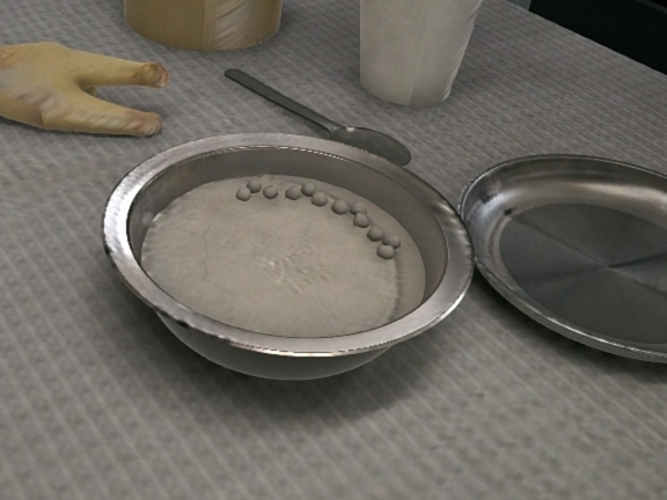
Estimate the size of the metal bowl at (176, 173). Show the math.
Physical span ≈ 13.3 cm
Edge pixels: (106, 255), (474, 255)
Span in the image = 474 - 106 = 368 px
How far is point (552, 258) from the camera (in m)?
0.393
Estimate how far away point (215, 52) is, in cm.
53.4
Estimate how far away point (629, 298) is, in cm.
37.5
